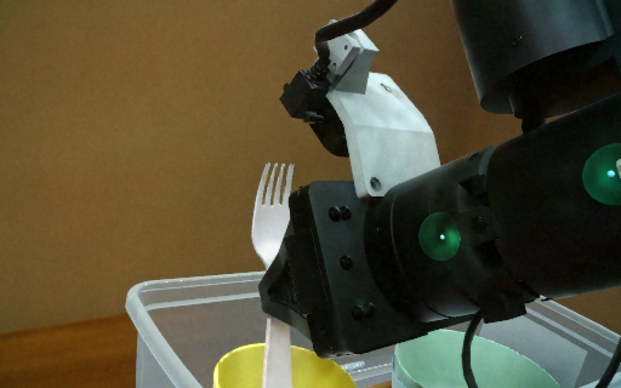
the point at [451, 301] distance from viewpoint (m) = 0.209
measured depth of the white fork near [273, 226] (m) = 0.318
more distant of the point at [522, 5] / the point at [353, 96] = point at [353, 96]
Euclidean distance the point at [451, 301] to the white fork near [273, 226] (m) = 0.132
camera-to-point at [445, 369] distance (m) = 0.468
